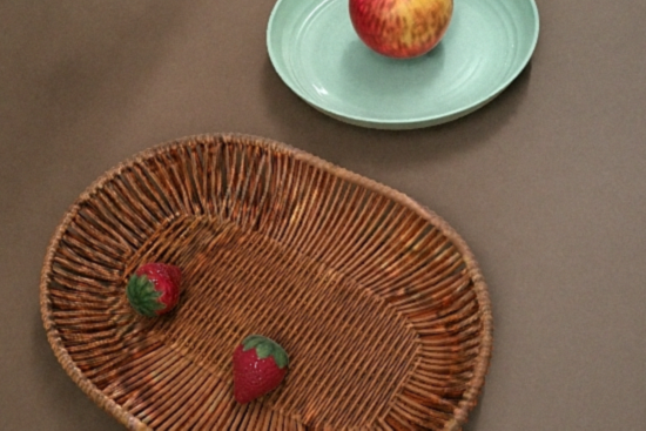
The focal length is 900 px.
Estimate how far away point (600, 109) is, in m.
0.618
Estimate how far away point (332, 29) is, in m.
0.701
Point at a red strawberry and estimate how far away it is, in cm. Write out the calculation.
Pixel: (142, 290)
Endpoints: (125, 290), (179, 290)
Size in pixels = 179 - 125 = 54 px
Actual size ~ 3.2 cm
Distance = focal length * actual size / size in pixels = 900 * 3.2 / 54 = 53.3 cm
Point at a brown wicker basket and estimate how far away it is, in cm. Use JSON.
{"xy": [101, 321], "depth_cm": 55.4}
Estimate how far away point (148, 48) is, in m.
0.727
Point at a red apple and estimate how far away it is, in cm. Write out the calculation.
Pixel: (418, 0)
Endpoints: (349, 5), (453, 5)
Size in pixels = 453 - 349 = 104 px
Actual size ~ 7.3 cm
Distance = focal length * actual size / size in pixels = 900 * 7.3 / 104 = 63.2 cm
